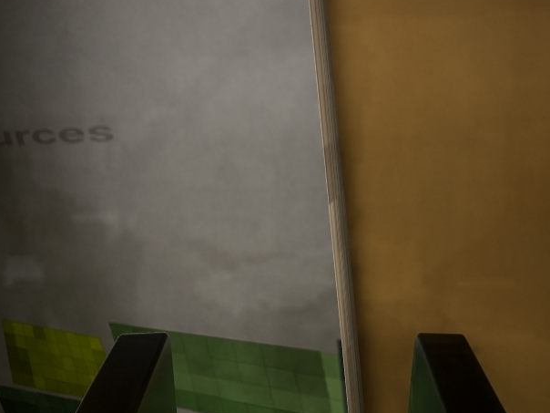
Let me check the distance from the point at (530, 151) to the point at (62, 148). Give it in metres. They're about 0.109 metres apart.
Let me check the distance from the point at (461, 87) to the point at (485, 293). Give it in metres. They're about 0.044 metres apart.
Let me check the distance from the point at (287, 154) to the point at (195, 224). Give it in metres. They're about 0.031 metres apart.
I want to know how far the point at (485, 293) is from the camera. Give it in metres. The depth is 0.117 metres.
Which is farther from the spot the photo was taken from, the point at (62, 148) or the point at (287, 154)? The point at (62, 148) is further away.
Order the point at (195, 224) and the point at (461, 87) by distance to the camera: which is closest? Closer: the point at (461, 87)
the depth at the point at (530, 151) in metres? The point at (530, 151) sits about 0.104 metres away.
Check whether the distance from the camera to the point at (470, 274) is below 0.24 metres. Yes.
